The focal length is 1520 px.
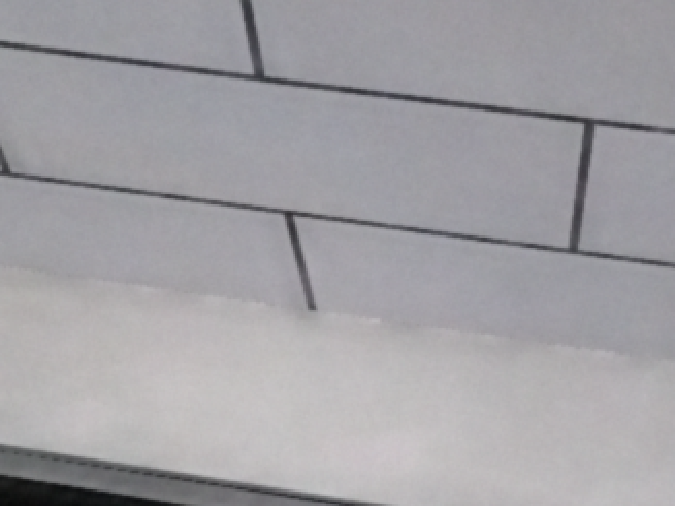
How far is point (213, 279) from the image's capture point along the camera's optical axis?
0.291 meters

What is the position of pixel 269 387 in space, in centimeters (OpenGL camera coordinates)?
(-1.3, -2.5, -28.6)

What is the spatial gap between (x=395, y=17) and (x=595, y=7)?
0.028m

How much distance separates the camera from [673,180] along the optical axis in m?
0.231

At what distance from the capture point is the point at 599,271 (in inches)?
10.20

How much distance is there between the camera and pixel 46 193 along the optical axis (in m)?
0.276

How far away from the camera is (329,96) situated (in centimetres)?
23.2

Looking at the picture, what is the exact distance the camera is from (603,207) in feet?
0.794

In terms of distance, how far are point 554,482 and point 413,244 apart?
0.050 meters

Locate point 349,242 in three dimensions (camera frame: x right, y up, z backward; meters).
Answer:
(0.002, 0.002, -0.269)

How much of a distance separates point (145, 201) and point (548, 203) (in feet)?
0.238

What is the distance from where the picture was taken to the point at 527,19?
0.206 meters

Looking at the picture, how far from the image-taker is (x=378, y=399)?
28.3 centimetres

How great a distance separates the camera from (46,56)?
239 mm

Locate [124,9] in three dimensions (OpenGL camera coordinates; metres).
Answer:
(-0.031, 0.035, -0.224)
